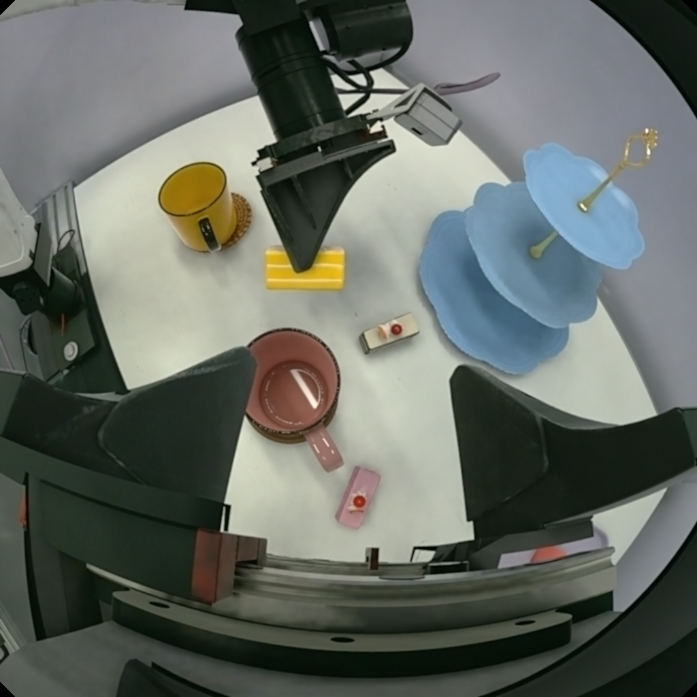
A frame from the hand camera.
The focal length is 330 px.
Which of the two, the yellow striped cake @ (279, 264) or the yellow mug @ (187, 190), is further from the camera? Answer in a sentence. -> For the yellow striped cake @ (279, 264) versus the yellow mug @ (187, 190), the deeper object is the yellow mug.
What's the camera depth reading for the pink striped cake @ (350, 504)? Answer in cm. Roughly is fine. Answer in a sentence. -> From the viewpoint of this photo, the pink striped cake @ (350, 504) is 33 cm away.
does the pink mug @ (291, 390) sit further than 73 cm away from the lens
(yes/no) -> no
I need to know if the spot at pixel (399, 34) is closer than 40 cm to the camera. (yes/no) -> yes
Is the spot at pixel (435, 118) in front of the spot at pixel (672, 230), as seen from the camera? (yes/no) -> yes
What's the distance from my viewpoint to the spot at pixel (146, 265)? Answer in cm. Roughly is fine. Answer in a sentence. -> Along the camera's viewing axis, the spot at pixel (146, 265) is 40 cm out.
